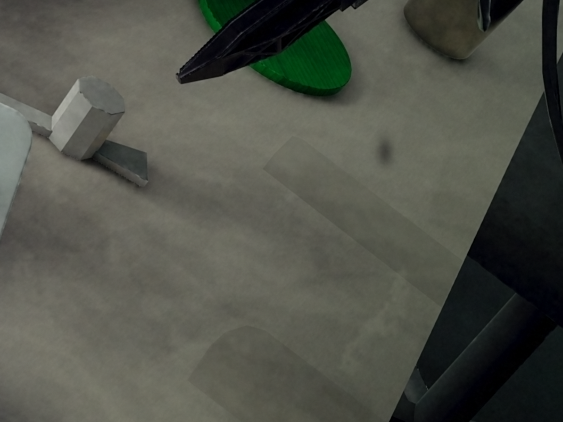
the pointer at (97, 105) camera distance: 78.8 cm
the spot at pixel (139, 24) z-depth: 91.1 cm
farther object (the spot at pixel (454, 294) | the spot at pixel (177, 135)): the spot at pixel (454, 294)
